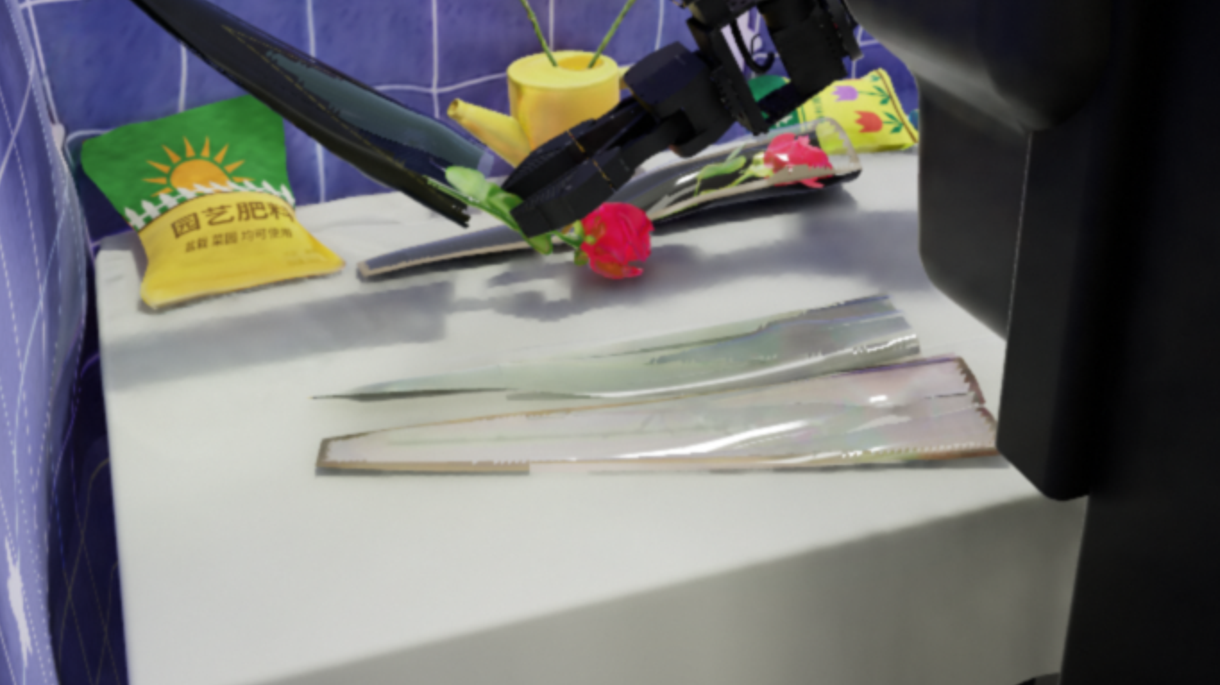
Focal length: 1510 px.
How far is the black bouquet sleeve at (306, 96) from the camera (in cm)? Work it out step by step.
True span ≈ 27.1 cm
Endpoints: (136, 6), (482, 190)
Span in the image = √((482 − 136)² + (190 − 6)²) = 392 px
Distance = focal length × true span ÷ span in the image = 1510 × 27.1 ÷ 392 = 104.4 cm
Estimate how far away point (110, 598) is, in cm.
140.2
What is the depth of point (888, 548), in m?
0.921
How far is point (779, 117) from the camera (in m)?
1.168
